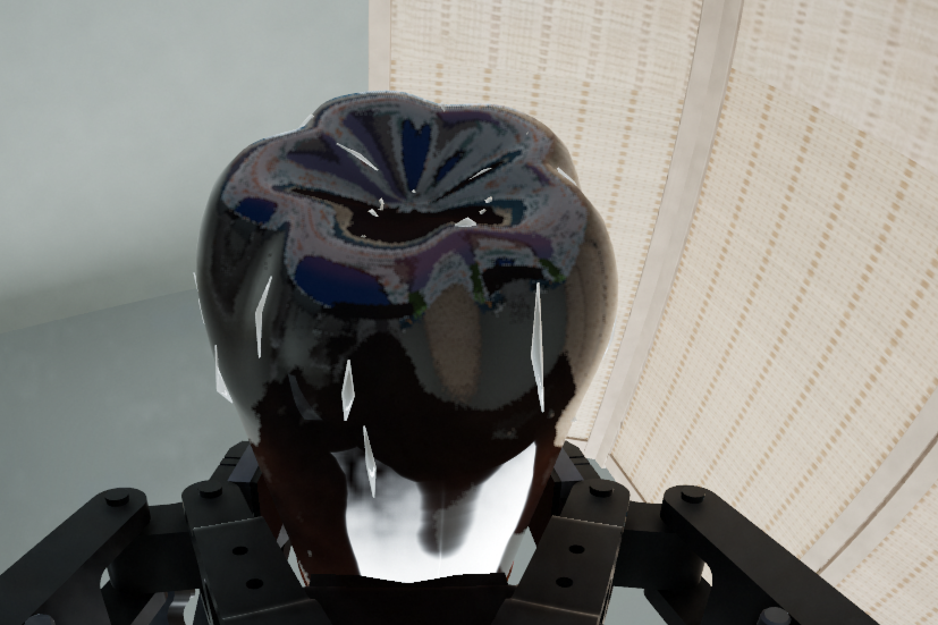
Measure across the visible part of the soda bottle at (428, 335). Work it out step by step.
Physical size ≈ 5.3 cm
Endpoints: (208, 341), (614, 331)
Apparent size = √((614 − 208)² + (341 − 331)²) = 406 px
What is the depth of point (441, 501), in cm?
7.8
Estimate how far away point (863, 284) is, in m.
0.49
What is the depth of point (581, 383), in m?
0.07
